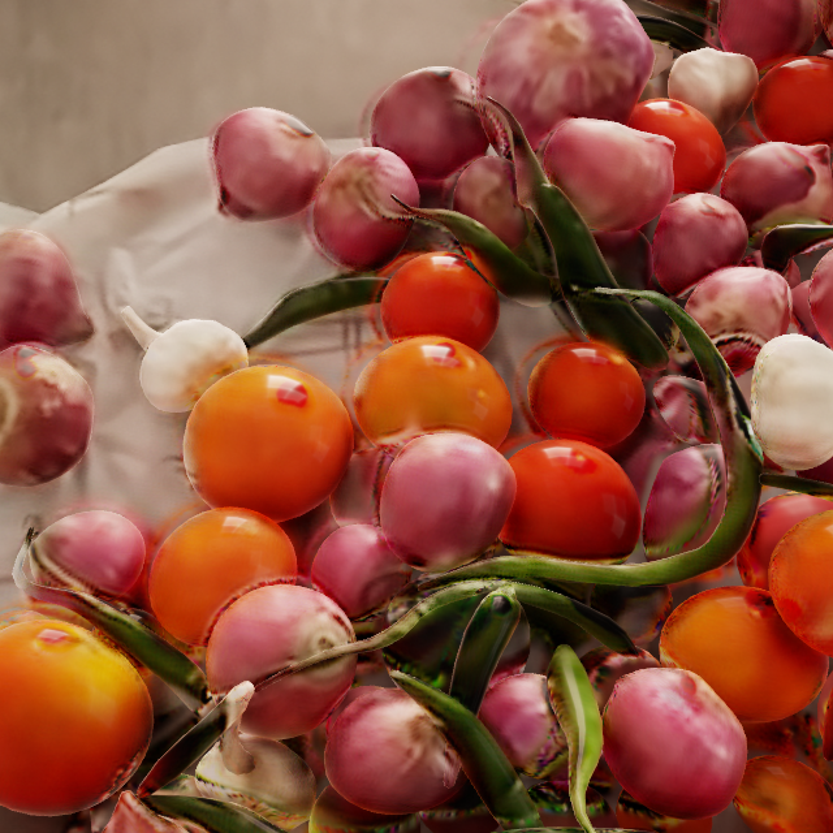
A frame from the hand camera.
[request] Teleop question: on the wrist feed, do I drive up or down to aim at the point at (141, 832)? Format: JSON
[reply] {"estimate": "down"}
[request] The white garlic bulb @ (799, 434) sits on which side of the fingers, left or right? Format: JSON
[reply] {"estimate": "right"}
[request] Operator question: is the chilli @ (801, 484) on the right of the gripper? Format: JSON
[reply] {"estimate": true}
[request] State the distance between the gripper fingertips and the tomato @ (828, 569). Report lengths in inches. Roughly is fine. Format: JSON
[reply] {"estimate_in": 10}
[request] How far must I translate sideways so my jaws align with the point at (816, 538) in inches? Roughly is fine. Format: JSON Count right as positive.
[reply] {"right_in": 4}
